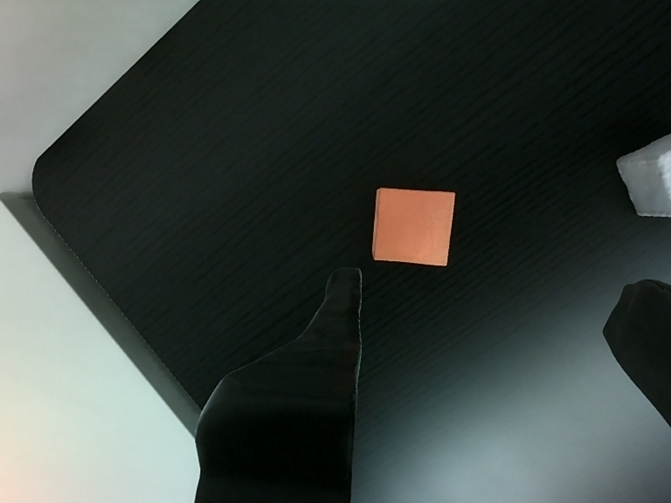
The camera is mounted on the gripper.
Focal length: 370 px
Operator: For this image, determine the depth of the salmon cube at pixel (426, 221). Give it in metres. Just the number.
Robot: 0.177
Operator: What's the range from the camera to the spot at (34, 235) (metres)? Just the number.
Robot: 0.222
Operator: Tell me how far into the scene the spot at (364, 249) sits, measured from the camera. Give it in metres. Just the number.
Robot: 0.215
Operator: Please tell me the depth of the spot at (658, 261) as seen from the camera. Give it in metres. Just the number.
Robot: 0.207
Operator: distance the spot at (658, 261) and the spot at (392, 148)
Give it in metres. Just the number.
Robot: 0.152
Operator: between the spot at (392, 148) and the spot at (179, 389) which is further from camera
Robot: spot at (179, 389)
